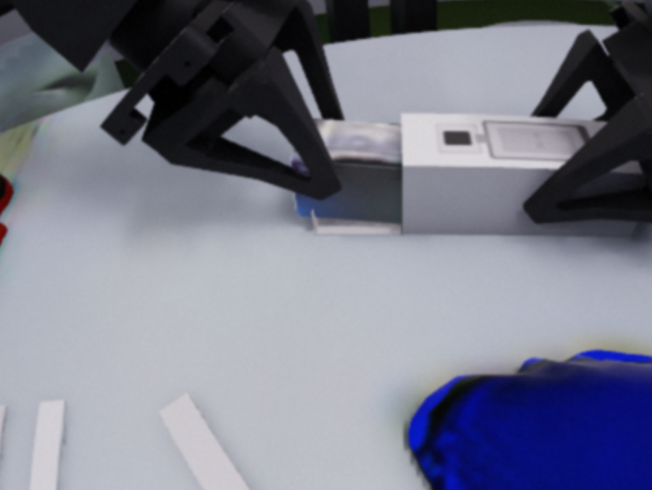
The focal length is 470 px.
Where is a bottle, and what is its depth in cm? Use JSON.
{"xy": [353, 158], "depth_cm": 21.0}
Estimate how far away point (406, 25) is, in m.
0.573
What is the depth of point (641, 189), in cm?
19.0
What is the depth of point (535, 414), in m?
0.133
